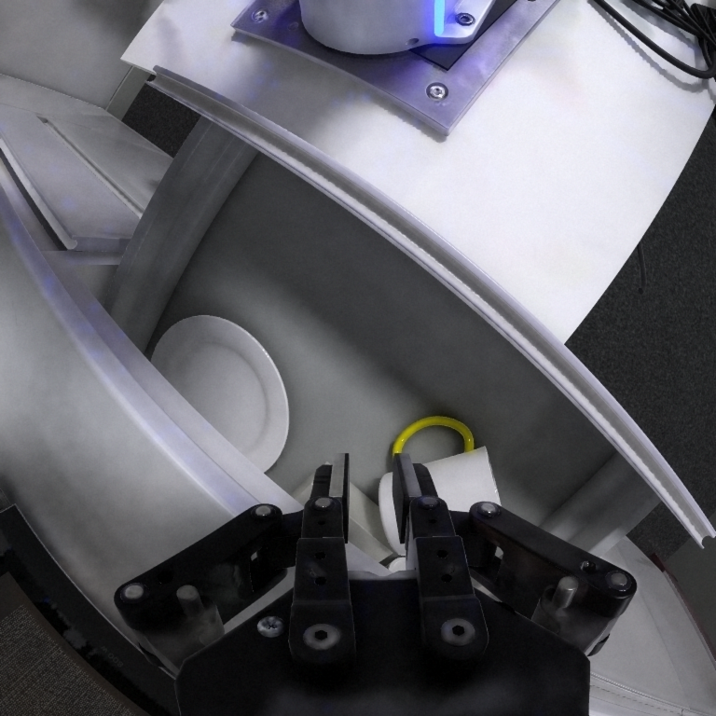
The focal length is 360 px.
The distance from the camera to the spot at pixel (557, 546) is 8 cm.
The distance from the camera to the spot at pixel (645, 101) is 19 cm.
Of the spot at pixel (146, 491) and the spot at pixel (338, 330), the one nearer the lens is the spot at pixel (146, 491).
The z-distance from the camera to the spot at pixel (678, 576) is 94 cm.
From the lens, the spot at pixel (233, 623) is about 19 cm away.
